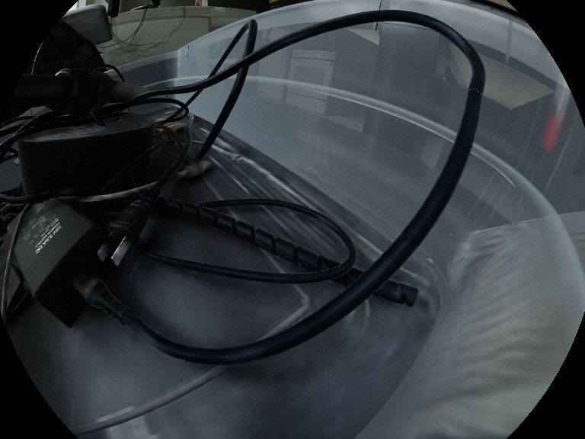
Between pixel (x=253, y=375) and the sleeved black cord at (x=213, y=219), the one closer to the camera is pixel (x=253, y=375).
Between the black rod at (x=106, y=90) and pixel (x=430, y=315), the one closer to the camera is pixel (x=430, y=315).
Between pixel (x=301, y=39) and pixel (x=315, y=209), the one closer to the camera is pixel (x=301, y=39).
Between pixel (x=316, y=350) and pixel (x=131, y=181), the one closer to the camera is pixel (x=316, y=350).
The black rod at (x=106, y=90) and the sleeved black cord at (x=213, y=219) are 5.7 inches apart.
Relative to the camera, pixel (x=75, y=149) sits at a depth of 3.2 inches.
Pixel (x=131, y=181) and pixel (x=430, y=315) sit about 8.1 inches from each other.
